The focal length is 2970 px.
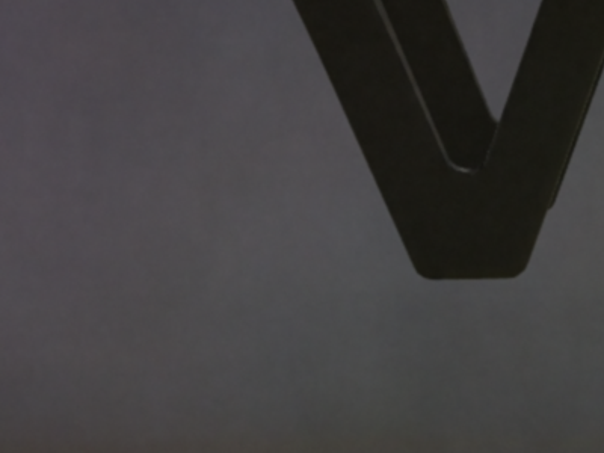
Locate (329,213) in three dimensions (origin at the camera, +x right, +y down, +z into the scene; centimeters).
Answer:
(0.8, -0.4, 84.4)

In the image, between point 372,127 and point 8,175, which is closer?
point 372,127

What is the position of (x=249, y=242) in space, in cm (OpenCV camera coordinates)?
(-1.5, 0.5, 85.3)

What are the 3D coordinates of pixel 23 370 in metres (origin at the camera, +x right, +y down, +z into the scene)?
(-0.082, 0.043, 0.879)

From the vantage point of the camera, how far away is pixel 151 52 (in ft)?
2.80

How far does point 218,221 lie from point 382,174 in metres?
0.46

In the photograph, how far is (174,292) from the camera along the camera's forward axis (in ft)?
2.83

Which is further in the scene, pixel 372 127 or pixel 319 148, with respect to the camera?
pixel 319 148

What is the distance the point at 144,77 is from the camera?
85.6cm

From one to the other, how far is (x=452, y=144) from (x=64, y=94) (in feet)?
1.27

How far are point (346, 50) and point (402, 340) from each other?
455mm

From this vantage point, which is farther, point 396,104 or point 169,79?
point 169,79

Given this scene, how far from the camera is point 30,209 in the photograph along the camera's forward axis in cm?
87.2

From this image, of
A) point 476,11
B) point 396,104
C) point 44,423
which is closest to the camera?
point 396,104

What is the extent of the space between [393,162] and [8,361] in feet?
1.63

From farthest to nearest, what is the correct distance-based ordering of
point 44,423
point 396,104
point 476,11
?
point 44,423
point 476,11
point 396,104

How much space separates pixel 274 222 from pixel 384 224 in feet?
0.11

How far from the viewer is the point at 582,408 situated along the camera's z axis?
82.9cm

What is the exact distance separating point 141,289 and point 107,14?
0.263 ft

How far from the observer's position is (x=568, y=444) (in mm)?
832

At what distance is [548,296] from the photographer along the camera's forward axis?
82.8 centimetres

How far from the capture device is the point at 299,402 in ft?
2.80

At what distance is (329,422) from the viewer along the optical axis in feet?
2.80
